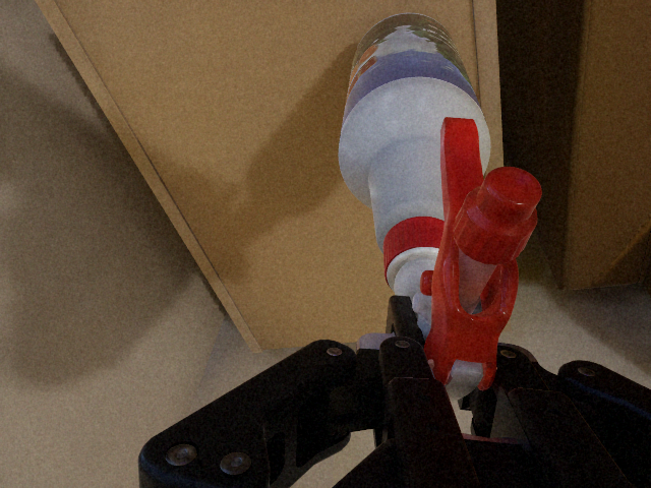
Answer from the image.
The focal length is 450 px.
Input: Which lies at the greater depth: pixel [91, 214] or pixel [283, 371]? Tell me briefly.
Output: My answer is pixel [91, 214].
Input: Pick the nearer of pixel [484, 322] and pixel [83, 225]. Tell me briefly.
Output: Pixel [484, 322] is nearer.
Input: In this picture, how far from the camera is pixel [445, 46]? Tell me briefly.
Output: 293mm from the camera.
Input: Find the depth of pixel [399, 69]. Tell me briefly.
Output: Somewhere near 249mm.
